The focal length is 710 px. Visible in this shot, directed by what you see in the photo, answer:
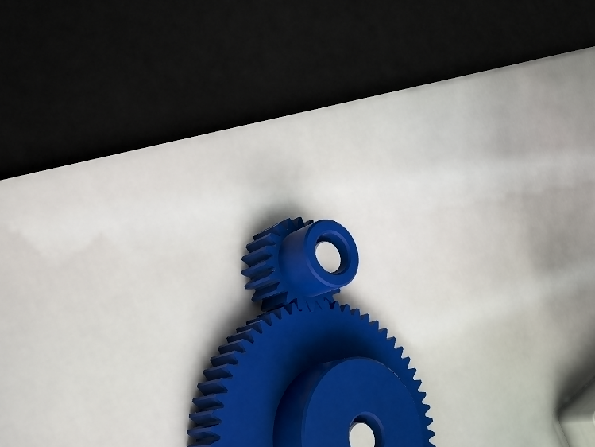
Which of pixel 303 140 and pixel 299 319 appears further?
pixel 303 140

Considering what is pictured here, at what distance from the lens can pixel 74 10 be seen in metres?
0.167

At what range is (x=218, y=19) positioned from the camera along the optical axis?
0.193 m

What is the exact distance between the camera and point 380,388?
15.4cm

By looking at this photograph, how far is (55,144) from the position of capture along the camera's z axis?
15.5cm

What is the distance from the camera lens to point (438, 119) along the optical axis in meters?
0.227

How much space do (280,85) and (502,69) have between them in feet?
0.331

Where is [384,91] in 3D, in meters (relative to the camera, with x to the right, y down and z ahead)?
(0.028, -0.042, 0.225)

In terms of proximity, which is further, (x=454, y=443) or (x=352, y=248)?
(x=454, y=443)

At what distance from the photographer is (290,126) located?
188mm

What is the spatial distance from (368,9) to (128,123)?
0.101 meters

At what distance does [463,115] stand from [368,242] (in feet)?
0.227

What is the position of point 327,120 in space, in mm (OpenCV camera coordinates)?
(8, -28, 197)

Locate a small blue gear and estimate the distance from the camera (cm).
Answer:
(287, 281), 16.0 cm

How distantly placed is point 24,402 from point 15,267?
2.5 centimetres

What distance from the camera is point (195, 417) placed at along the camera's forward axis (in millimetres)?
147

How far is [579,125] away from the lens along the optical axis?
0.281 m

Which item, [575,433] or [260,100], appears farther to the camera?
[575,433]
